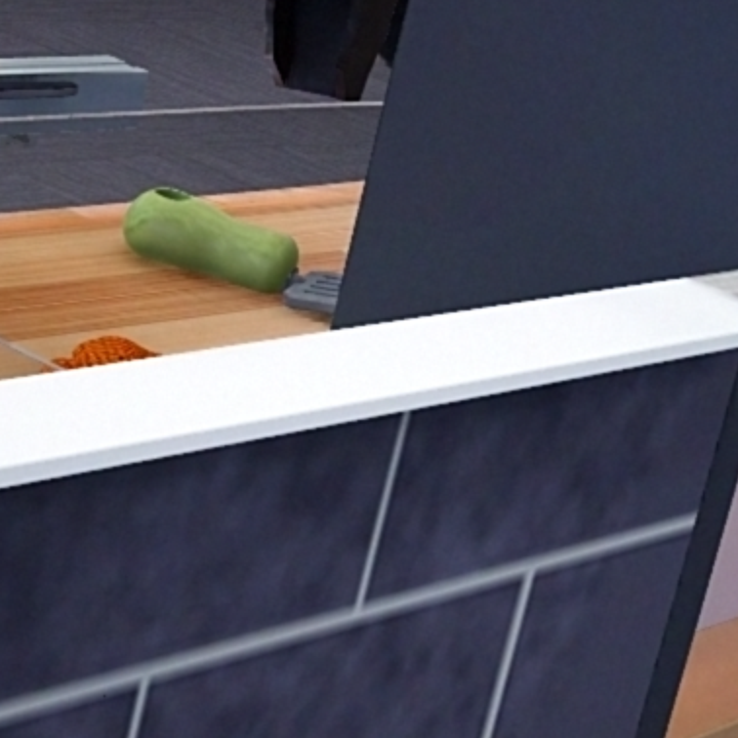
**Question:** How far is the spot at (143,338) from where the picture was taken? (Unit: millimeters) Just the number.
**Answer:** 750

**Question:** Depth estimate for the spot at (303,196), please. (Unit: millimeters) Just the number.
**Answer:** 925

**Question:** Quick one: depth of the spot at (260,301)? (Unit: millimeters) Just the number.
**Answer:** 805

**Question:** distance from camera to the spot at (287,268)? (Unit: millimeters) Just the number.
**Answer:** 813

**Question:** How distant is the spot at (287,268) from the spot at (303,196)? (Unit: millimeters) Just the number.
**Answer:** 115

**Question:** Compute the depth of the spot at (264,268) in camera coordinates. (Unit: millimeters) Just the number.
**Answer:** 810

